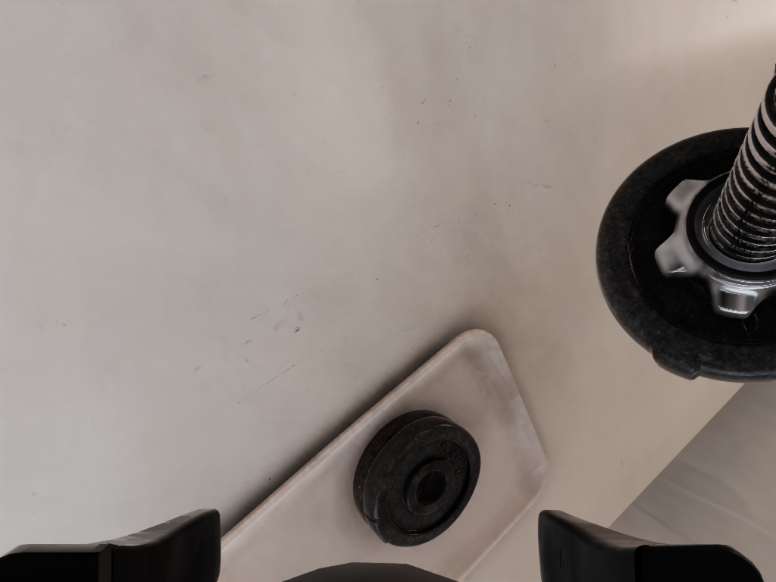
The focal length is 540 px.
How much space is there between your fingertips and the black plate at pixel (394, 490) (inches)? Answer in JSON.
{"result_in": 7.7}
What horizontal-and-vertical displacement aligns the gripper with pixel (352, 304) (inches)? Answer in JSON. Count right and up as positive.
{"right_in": -0.8, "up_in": 3.0}
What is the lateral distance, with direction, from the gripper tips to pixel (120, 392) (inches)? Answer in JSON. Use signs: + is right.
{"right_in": -5.4}
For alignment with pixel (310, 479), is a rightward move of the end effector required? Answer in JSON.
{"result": false}
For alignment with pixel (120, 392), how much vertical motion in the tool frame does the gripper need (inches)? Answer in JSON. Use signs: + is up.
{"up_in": 1.2}
